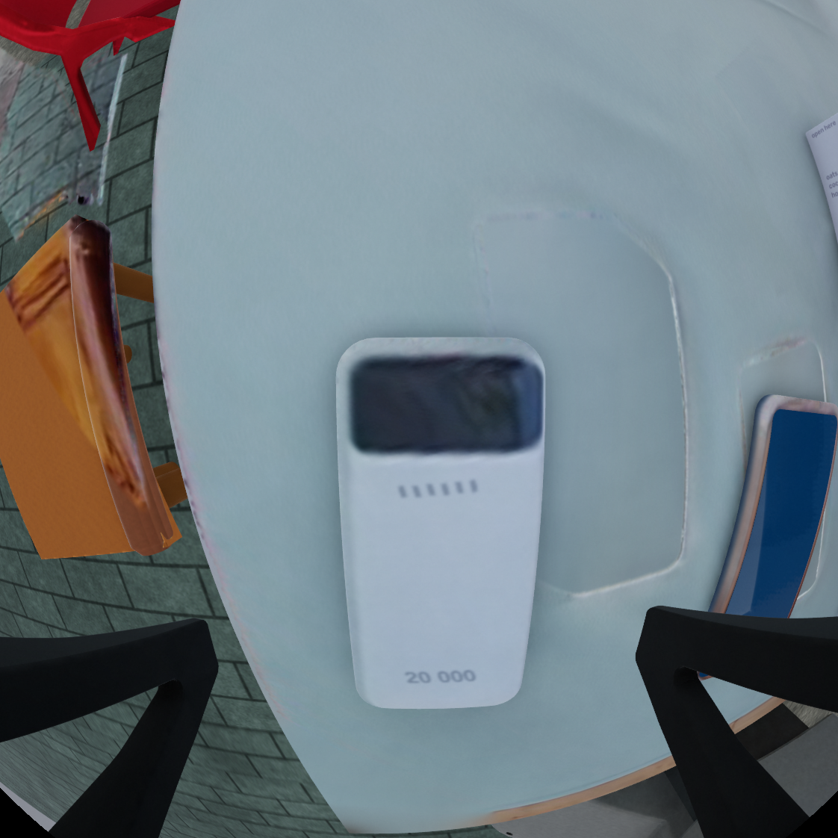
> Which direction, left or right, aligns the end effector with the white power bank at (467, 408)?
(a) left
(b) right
(b)
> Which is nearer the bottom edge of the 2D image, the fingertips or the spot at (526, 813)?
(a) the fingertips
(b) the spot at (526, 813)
(b)
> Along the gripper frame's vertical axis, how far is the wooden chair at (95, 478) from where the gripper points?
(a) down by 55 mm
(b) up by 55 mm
(a)
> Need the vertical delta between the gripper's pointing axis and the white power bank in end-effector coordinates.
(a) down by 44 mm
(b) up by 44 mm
(b)
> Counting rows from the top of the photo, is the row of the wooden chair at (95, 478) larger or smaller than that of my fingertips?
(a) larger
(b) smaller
(b)
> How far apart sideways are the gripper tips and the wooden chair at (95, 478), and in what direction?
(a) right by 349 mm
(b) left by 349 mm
(b)
